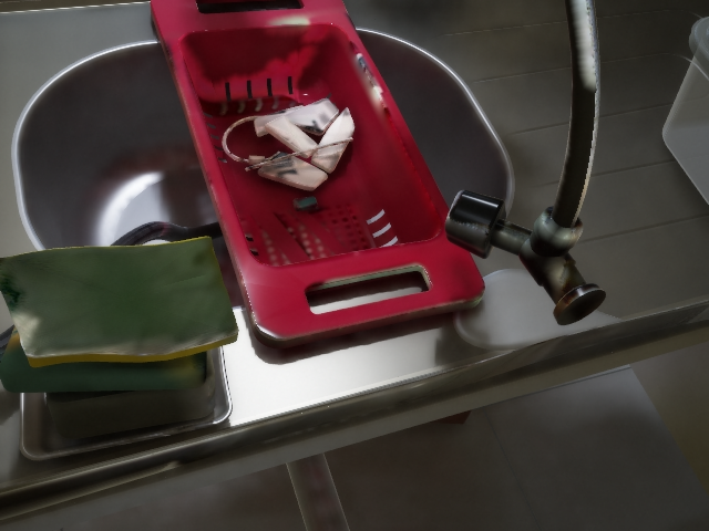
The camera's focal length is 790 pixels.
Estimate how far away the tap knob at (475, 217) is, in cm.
58.6
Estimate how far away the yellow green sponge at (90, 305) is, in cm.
43.6
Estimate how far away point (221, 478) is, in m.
0.552
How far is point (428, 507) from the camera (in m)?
1.560
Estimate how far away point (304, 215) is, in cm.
75.7
